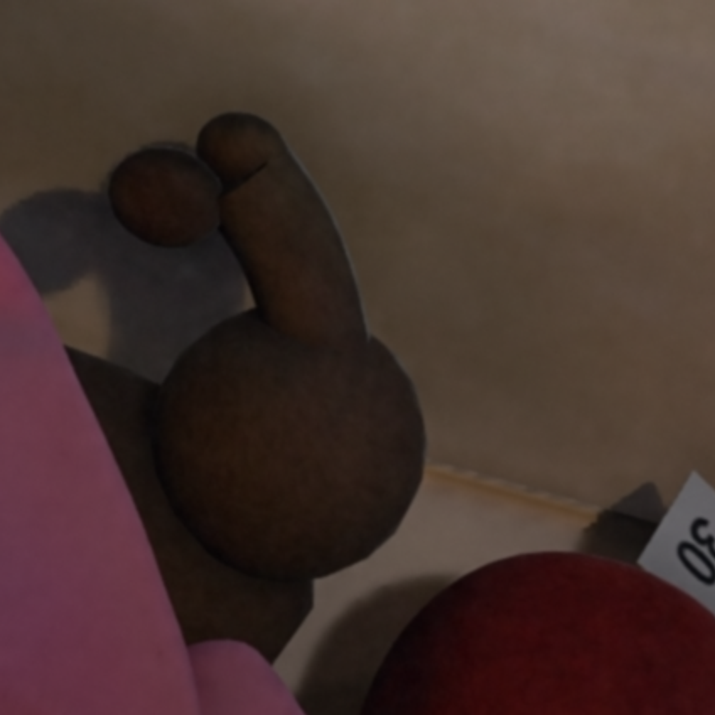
> Estimate, in the real 3D scene, the distance from the point at x=486, y=115 to the point at x=243, y=665.
About 4.5 in
> What distance separates the point at x=208, y=174 from the camera?
About 25.8 in
> Compute the depth of the point at x=705, y=196 in camera coordinates.
About 26.4 in
> Camera-to-point at x=486, y=115 range?
About 26.4 in
> In the actual world, the point at x=650, y=198 is how far from the point at x=321, y=643?
About 4.5 in
> Which of these two is further from the camera: the point at x=321, y=643, the point at x=243, y=665?
The point at x=321, y=643
> Give an estimate of the distance between the point at x=137, y=63 and the point at x=208, y=174.
About 1.5 in
> Range to the point at x=650, y=198?
About 26.5 in
